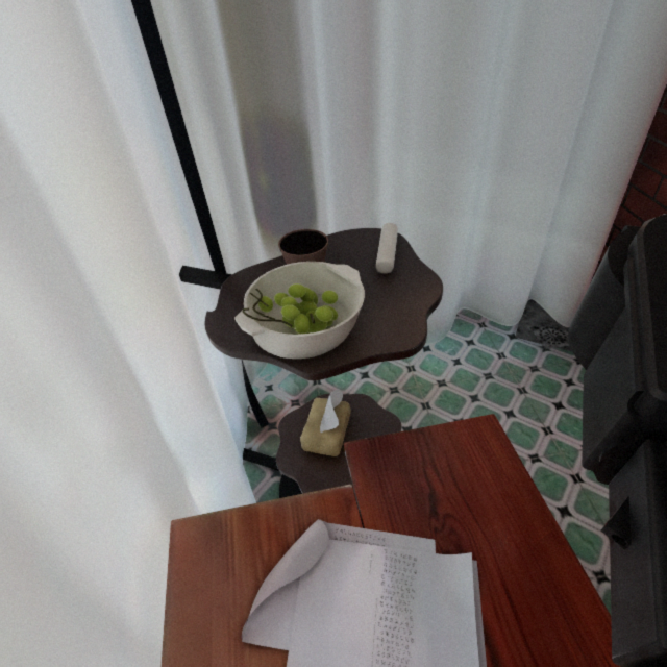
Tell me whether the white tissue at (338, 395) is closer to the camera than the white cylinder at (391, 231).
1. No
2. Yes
1. No
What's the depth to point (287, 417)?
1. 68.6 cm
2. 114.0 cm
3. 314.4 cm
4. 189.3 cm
2. 114.0 cm
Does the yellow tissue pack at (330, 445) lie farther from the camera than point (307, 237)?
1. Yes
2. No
1. Yes
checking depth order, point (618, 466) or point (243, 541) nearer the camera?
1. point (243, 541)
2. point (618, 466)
2. point (618, 466)
